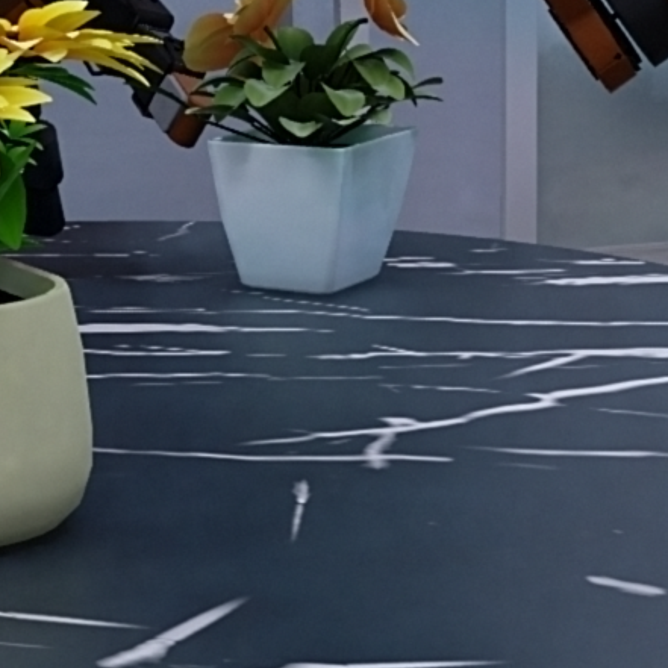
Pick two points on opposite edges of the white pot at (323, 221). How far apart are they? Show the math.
Real size ≈ 10.4 cm
Edge pixels: (216, 188), (413, 70)
Size in the image = √((413 - 216)² + (188 - 70)²) = 230 px
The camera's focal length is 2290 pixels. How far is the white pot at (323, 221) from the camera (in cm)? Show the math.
Distance from the camera = focal length × real size / size in the image = 2290 × 10.4 / 230 = 103.5 cm
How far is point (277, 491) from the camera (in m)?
0.75
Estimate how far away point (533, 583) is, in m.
0.65
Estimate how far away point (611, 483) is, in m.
0.74
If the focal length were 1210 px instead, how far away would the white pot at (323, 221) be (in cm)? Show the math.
Distance from the camera = focal length × real size / size in the image = 1210 × 10.4 / 230 = 54.7 cm
